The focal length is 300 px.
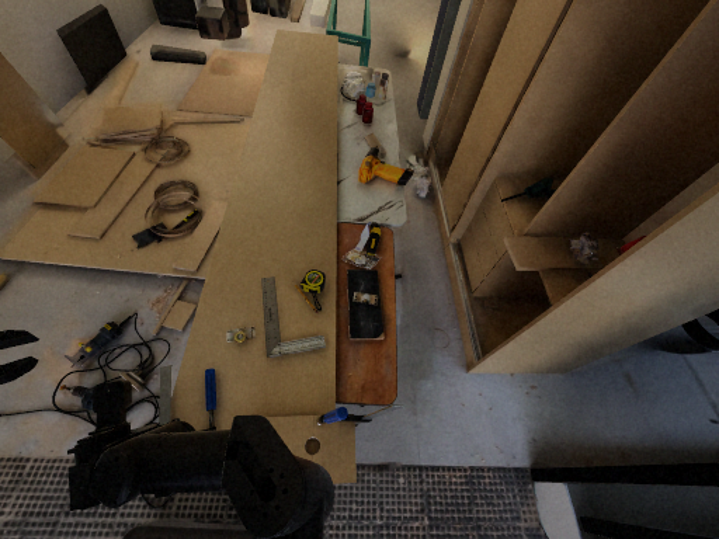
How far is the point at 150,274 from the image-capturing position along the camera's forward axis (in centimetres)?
182.8

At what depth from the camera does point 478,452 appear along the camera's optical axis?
1.450 m

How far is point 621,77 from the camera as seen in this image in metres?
1.189

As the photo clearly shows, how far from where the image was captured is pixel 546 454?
146.9 centimetres

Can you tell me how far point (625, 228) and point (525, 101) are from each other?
0.675 m

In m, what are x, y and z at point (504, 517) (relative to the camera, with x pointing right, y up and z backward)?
(0.637, -1.086, -1.334)

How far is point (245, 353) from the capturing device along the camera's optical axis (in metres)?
0.828

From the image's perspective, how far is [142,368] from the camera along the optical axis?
149.8cm

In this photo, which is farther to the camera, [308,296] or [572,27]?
[572,27]

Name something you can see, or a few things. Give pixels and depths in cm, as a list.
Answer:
- steel try square (268, 301): 91.7 cm
- large light wood panel (274, 188): 119.2 cm
- yellow tape measure (319, 280): 92.9 cm
- black board (365, 323): 91.4 cm

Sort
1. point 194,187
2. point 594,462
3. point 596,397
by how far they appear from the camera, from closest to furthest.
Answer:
point 594,462
point 596,397
point 194,187

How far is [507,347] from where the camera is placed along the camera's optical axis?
1325 millimetres

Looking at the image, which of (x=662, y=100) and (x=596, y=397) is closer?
(x=662, y=100)

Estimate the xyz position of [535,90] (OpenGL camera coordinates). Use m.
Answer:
(0.709, 0.720, -1.224)

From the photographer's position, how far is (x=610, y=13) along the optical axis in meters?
1.019

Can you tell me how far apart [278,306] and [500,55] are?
1600 millimetres

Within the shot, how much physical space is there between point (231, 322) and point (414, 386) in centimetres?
108.1

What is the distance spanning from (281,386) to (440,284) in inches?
54.88
